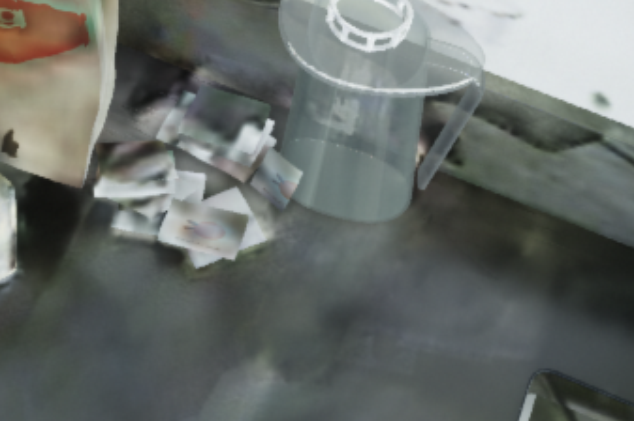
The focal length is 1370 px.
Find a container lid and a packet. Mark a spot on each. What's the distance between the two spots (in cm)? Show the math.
Container lid: pixel (317, 31), depth ≈ 87.6 cm
Packet: pixel (132, 158), depth ≈ 100.8 cm
Difference in the image plane ≈ 14.5 cm
Depth difference = 100.8 - 87.6 = 13.2 cm
Straight-line distance = √(difference in the image plane² + depth difference²) = √(14.5² + 13.2²) = 19.6 cm
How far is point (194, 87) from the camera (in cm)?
107.0
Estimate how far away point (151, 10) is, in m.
1.04
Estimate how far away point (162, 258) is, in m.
0.98
